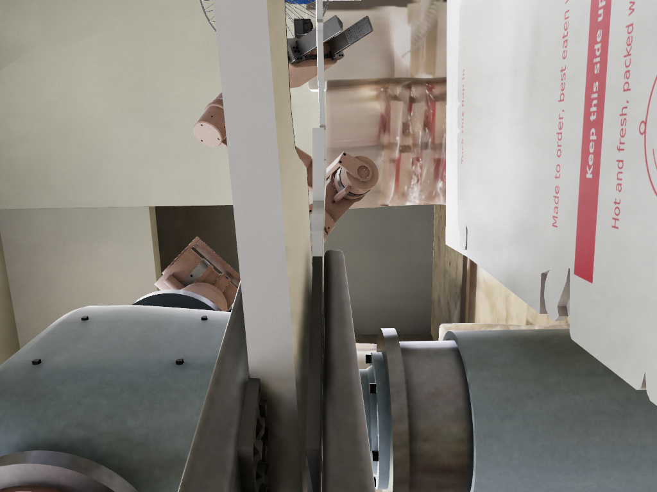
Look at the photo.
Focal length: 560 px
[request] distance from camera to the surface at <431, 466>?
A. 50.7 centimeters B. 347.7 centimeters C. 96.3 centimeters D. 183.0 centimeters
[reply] A
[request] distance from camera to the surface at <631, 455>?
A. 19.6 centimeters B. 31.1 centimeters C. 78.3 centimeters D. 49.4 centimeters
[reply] D
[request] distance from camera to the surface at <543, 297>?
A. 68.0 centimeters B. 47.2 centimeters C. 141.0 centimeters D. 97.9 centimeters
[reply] B
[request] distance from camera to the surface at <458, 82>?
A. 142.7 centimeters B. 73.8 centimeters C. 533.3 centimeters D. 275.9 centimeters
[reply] B
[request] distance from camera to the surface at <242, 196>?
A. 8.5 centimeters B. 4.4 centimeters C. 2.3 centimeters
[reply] A
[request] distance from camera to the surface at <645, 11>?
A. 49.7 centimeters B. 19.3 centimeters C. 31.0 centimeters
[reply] C
